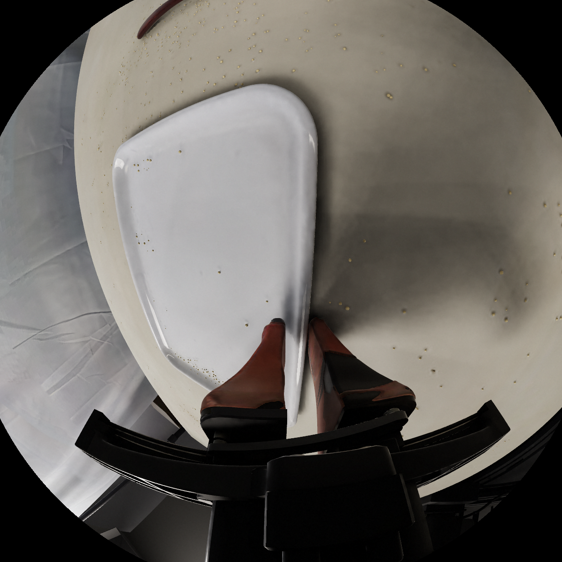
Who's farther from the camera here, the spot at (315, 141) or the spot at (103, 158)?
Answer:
The spot at (103, 158).
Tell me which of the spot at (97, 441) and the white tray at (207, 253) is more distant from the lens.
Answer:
The white tray at (207, 253).
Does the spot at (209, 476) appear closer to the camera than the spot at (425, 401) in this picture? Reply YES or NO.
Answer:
YES.
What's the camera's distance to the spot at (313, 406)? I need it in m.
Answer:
Approx. 0.159 metres.
